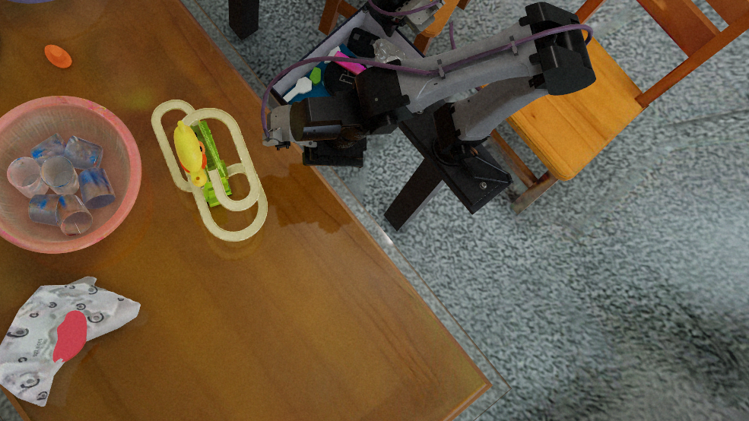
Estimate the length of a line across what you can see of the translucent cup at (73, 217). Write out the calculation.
Actual span ≈ 6.8 cm
Opposite edges: (63, 196), (81, 233)
Span in the image = √((81 - 63)² + (233 - 196)²) = 41 px
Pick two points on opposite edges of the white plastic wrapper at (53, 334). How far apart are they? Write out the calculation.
Actual span ≈ 20.6 cm
Opposite edges: (1, 385), (102, 288)
Span in the image = √((102 - 1)² + (385 - 288)²) = 140 px
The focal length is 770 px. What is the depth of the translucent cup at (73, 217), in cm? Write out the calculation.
Depth = focal length · actual span / span in the image = 770 · 6.8 / 41 = 127.7 cm
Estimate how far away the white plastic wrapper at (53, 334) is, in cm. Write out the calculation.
Depth = focal length · actual span / span in the image = 770 · 20.6 / 140 = 113.3 cm
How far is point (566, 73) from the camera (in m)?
0.982
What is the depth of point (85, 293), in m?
1.226
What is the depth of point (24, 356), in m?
1.190
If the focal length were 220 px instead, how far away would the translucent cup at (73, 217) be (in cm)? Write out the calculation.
Depth = focal length · actual span / span in the image = 220 · 6.8 / 41 = 36.5 cm
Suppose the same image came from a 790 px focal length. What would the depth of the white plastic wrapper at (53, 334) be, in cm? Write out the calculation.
Depth = focal length · actual span / span in the image = 790 · 20.6 / 140 = 116.2 cm
